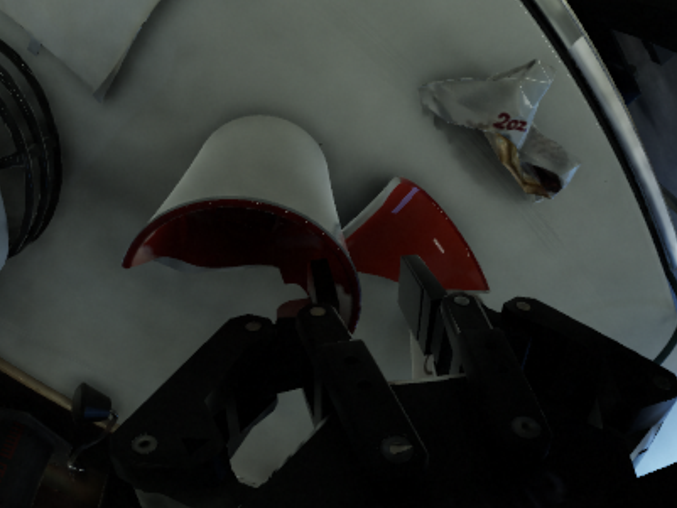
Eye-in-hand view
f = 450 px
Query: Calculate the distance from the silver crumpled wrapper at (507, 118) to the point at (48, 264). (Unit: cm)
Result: Around 30.1 cm
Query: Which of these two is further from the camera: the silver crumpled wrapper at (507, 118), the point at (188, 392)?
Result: The silver crumpled wrapper at (507, 118)
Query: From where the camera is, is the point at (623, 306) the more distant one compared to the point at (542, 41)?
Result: Yep
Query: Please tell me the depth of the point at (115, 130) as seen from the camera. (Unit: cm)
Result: Around 22.2 cm
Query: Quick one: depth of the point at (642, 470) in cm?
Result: Around 56.2 cm
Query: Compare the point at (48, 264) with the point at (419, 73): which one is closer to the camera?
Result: The point at (419, 73)
